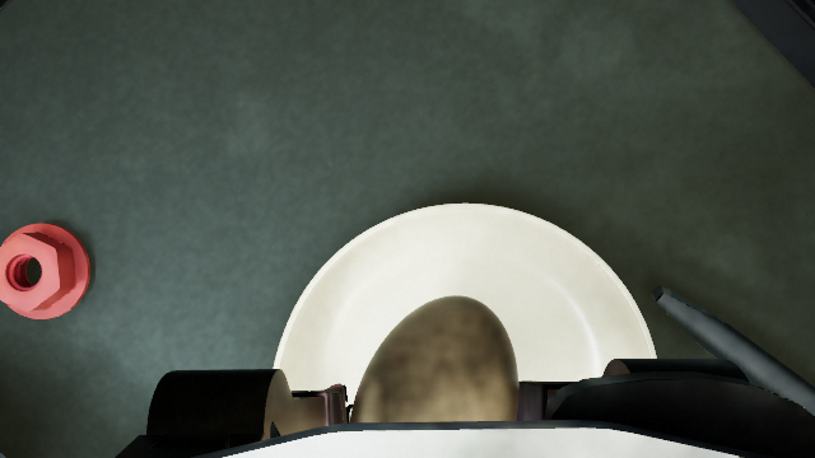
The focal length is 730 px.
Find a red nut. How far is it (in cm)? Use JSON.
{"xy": [36, 241], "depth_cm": 24.3}
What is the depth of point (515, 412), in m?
0.178
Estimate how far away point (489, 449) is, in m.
0.076
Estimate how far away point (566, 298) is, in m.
0.244
